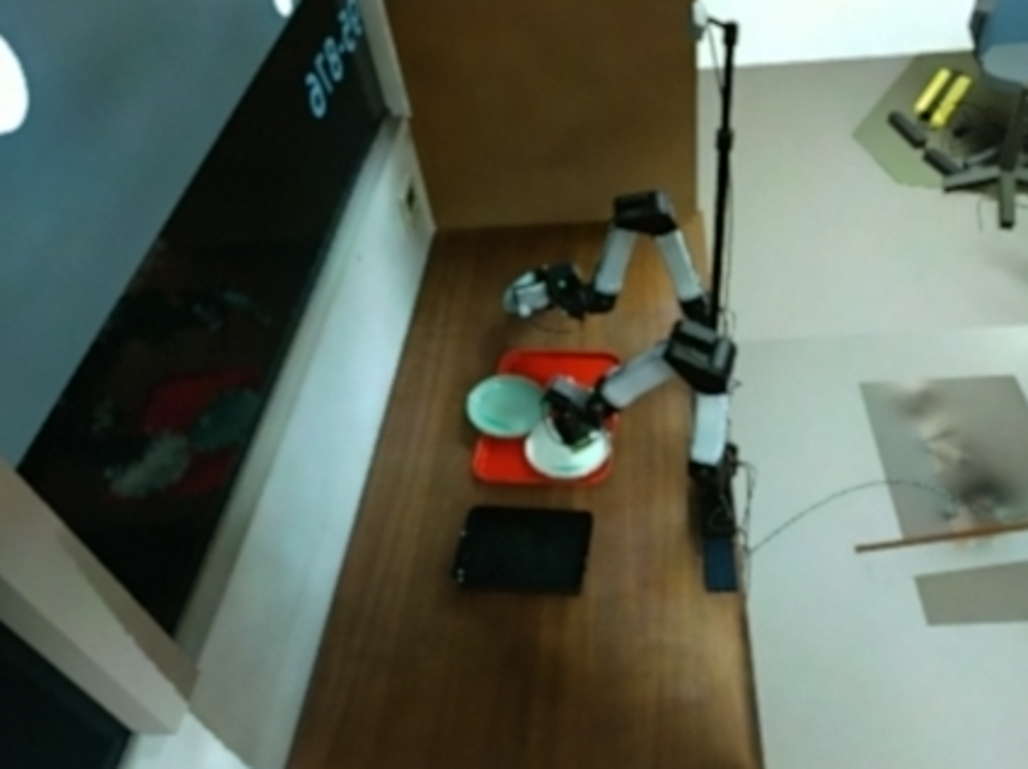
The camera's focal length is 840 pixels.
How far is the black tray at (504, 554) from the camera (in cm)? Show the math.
Physical size ≈ 26.7 cm
Edges: (457, 546), (590, 554)
Size in pixels = √((590 − 457)² + (554 − 546)²) = 133 px
Depth = focal length × physical size ÷ size in pixels = 840 × 26.7 ÷ 133 = 168.6 cm
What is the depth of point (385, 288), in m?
2.07
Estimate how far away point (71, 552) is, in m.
0.94
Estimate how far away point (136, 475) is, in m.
1.13
